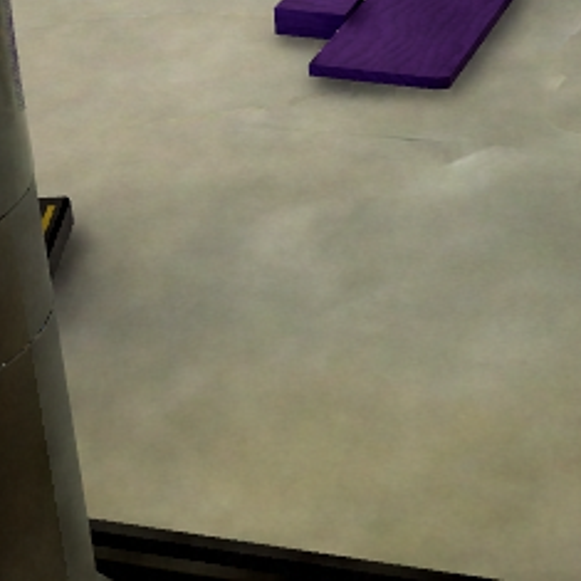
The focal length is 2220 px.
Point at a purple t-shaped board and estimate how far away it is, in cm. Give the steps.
Position in the image: (421, 8)
Opposite edges: (274, 14), (489, 33)
Apparent size = √((489 - 274)² + (33 - 14)²) = 216 px
Actual size ≈ 10.4 cm
Distance = focal length · actual size / apparent size = 2220 · 10.4 / 216 = 106.9 cm
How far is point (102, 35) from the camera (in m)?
1.091
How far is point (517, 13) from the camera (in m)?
1.066
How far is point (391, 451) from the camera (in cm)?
72.4
